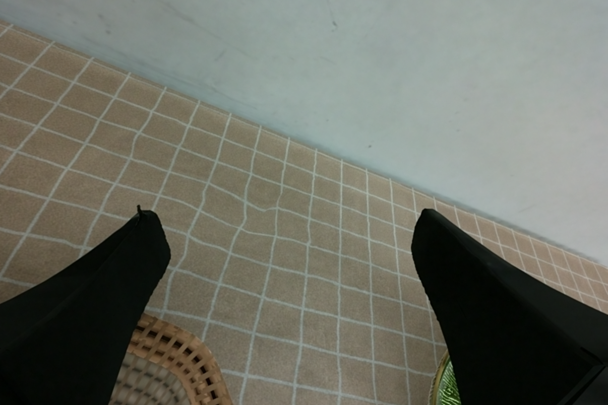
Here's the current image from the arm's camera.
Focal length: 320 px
[request] Along the viewing direction, how far away is the surface at (112, 91)? In centimetres, please.
[reply] 41.2 cm
[request] can u tell if the surface at (528, 47) is left or right of gripper
[reply] right
[request] In the wrist image, what vertical offset does the surface at (528, 47) have from the end effector's pointing axis? In centimetres, please.
[reply] up 1.7 cm
[request] The surface at (112, 91) right of the gripper?
[reply] no
[request] From this vantage point, how far off is the surface at (528, 47)? In centimetres, please.
[reply] 36.7 cm
